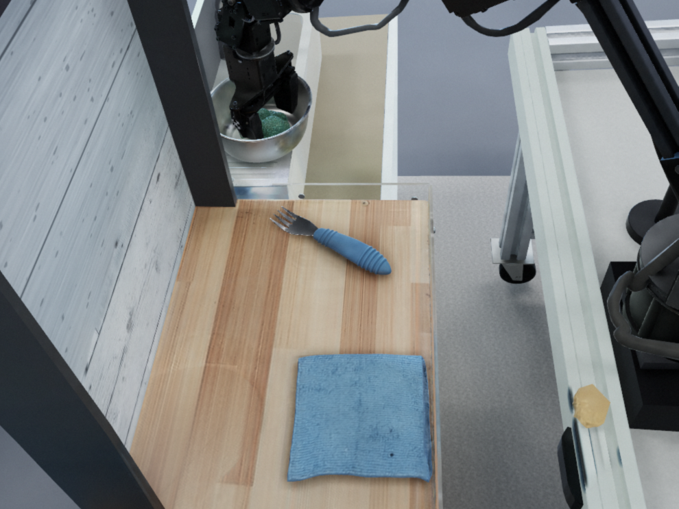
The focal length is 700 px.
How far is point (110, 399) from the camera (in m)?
0.552
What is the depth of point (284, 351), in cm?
63.1
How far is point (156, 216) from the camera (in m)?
0.648
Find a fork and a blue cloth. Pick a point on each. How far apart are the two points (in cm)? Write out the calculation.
Fork: at (351, 248), depth ≈ 67.2 cm
Blue cloth: at (354, 424), depth ≈ 56.7 cm
Difference across the image ≈ 14.1 cm
Depth difference = 67.2 − 56.7 = 10.5 cm
Total distance = √(difference across the image² + depth difference²) = √(14.1² + 10.5²) = 17.6 cm
